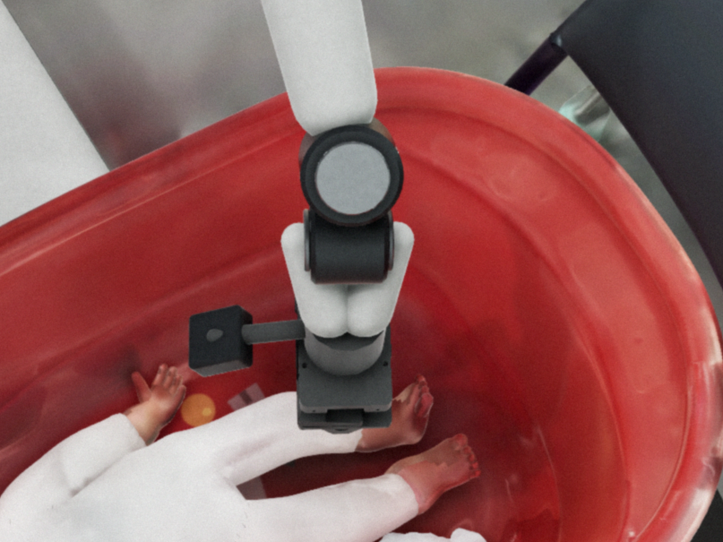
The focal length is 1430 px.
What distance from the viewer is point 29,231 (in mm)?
1022

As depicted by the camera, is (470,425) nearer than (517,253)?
No

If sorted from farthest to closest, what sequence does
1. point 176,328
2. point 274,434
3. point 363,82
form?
point 176,328 → point 274,434 → point 363,82

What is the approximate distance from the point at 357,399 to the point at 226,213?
0.210 metres

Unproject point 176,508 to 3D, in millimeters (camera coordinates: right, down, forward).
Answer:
(-138, 178, 1075)

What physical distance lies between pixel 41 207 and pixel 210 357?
0.165 metres

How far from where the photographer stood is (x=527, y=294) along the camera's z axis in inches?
42.76

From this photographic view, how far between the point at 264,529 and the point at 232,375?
16.8 centimetres

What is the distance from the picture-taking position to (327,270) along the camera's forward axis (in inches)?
36.42

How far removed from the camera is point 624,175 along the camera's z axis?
1.038 meters

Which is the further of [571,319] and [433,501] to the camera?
[433,501]

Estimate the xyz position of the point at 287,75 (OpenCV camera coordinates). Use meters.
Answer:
(-0.045, -0.119, 0.875)

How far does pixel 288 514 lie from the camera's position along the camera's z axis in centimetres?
107.8

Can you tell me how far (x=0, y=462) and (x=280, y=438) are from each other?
0.768 feet

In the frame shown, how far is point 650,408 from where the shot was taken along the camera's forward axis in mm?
997

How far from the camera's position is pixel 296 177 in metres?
1.120

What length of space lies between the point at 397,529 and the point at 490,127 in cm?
33.4

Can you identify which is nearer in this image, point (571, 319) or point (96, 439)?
point (571, 319)

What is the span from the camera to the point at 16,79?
5.024ft

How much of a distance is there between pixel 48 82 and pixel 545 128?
2.283ft

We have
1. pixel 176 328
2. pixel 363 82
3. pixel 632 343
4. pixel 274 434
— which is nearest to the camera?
pixel 363 82

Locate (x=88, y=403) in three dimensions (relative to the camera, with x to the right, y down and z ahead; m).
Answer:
(-0.224, 0.109, 1.181)

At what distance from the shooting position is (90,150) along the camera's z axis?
5.014 ft
